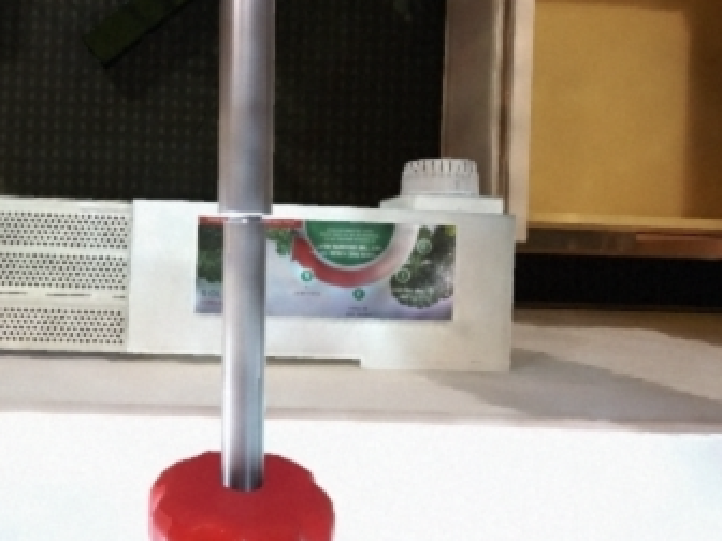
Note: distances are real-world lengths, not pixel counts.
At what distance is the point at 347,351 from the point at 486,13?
0.408 m

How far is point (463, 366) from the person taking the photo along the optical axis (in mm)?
456

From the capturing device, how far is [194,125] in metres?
0.939

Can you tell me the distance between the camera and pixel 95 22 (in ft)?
2.833

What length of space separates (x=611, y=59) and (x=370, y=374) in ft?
1.771

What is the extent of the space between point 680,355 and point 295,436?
511mm

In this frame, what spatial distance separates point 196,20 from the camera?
3.051 feet

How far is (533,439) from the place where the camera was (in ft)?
0.888

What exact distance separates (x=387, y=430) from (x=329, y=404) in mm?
80

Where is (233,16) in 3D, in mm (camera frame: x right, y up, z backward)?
(-19, 37, -71)

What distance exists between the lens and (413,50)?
42.48 inches

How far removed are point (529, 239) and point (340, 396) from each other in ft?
2.212

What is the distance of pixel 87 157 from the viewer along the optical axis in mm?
872

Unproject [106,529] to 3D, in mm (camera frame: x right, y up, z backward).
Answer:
(-111, -112, -208)

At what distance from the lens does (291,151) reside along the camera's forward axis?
1006 mm

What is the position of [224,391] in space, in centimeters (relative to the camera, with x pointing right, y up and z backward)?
(-2.1, -1.8, -7.7)

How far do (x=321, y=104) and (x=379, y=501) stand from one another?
89.1cm

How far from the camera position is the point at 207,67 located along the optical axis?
94.2cm
